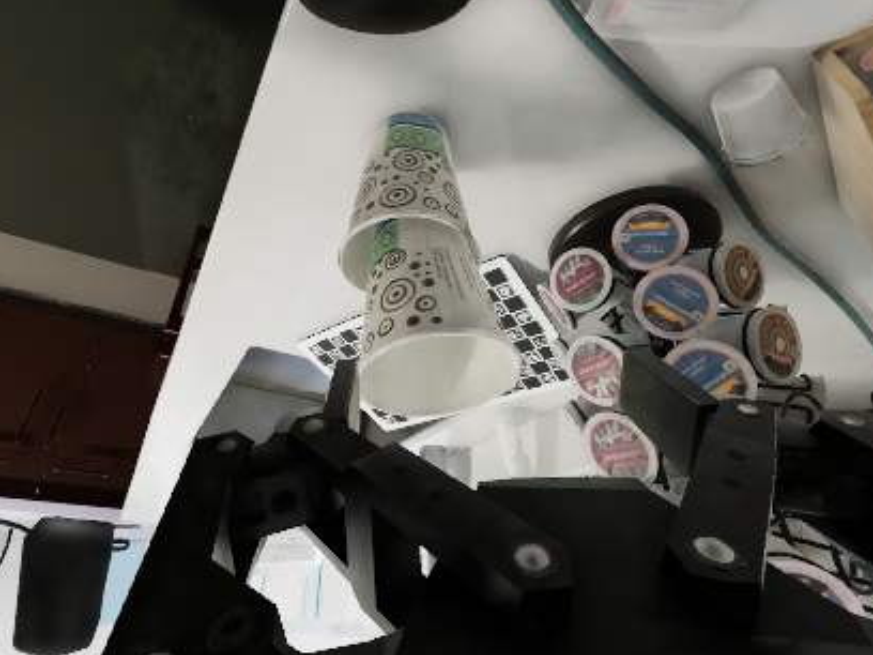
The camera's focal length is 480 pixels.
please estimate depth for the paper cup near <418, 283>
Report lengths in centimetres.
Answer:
around 25 cm
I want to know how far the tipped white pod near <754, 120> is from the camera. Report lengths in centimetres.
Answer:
around 30 cm
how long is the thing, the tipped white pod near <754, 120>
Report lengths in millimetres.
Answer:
around 61 mm
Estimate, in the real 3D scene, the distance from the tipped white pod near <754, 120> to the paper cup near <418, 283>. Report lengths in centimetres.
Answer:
around 24 cm
